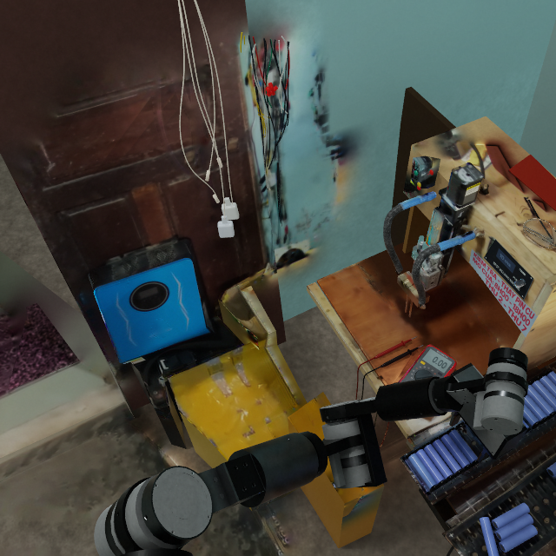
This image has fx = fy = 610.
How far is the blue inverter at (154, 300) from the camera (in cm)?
172.1
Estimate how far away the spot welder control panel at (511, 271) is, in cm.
112.4
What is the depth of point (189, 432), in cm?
183.6
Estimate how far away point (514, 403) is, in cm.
84.7
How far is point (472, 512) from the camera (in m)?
1.134
